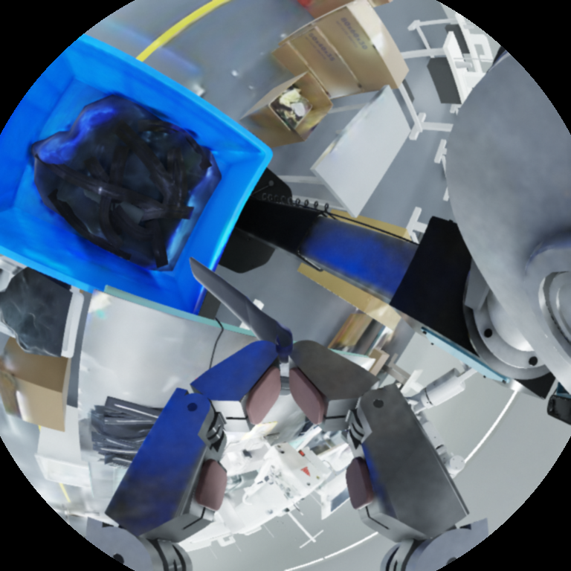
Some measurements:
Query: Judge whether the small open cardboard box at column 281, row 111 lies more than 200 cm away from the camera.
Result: No
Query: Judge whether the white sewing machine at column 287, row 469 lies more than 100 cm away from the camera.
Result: No
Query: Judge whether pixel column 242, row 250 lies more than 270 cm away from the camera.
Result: No
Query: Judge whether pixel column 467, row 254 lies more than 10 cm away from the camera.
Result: Yes
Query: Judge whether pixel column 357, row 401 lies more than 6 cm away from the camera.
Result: Yes
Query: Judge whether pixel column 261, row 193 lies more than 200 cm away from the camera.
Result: No
